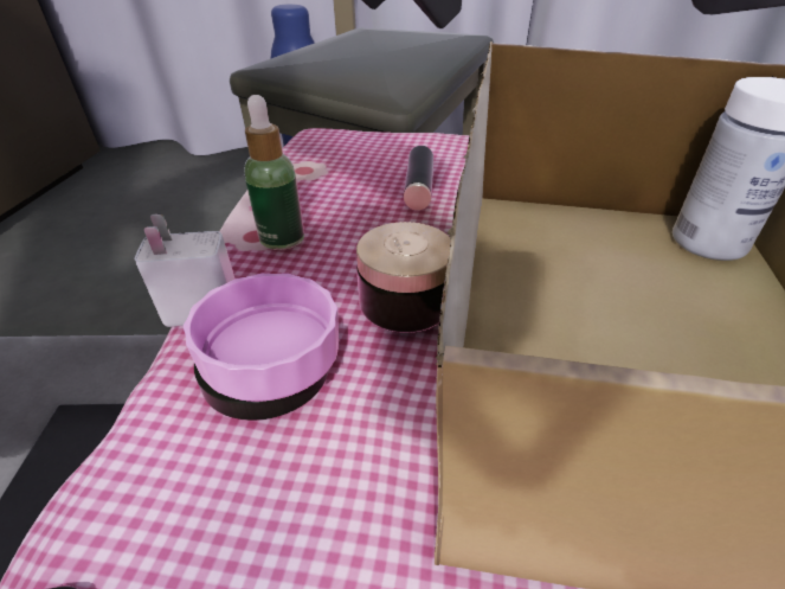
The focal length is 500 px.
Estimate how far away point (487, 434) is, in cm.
12.7
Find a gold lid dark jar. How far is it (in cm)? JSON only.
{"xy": [425, 303], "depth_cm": 26.3}
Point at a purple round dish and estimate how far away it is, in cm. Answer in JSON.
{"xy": [226, 328], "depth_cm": 25.3}
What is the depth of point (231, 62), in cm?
133.6
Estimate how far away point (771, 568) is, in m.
0.150
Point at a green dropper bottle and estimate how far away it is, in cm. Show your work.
Location: (271, 193)
Edges: (268, 161), (281, 250)
Size in the image = sqrt((281 - 268)^2 + (250 - 161)^2) = 90 px
Real size: about 5.8 cm
Depth = focal length * real size / size in the image = 500 * 5.8 / 90 = 32.2 cm
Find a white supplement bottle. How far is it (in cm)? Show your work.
Location: (725, 218)
Edges: (711, 259), (765, 129)
Size in the image = sqrt((765 - 711)^2 + (259 - 129)^2) = 141 px
Real size: about 8.2 cm
Depth = focal length * real size / size in the image = 500 * 8.2 / 141 = 29.1 cm
